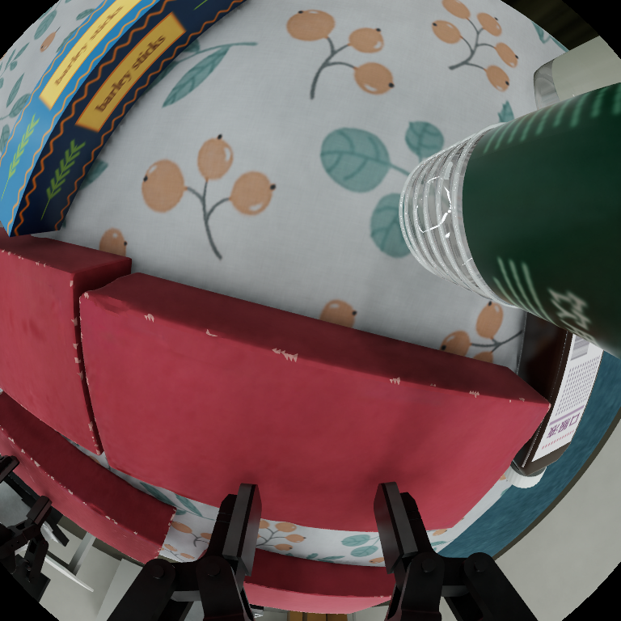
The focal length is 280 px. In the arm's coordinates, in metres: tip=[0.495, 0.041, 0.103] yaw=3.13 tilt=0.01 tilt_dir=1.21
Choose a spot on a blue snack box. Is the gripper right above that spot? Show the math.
Blue snack box: at (50, 161)
Spot straight below the gripper: (318, 478)
Error right in the image ~ -0.137 m
Error up in the image ~ 0.156 m
Image right, in the arm's axes = (cos(yaw), sin(yaw)) = (cos(3.13), sin(3.13)) = (-1.000, 0.012)
Image up, in the arm's axes = (-sin(yaw), cos(yaw)) = (-0.012, -1.000)
Move = error right * image right + error up * image up = -0.137 * (-1.000, 0.012) + 0.156 * (-0.012, -1.000) = (0.135, -0.158) m
Target = tip + move = (0.495, 0.041) + (0.135, -0.158) = (0.630, -0.117) m
Length of the move = sqrt(0.135**2 + (-0.158)**2) = 0.208 m
Lined up (within 0.02 m)? 0.208 >= 0.02, so no
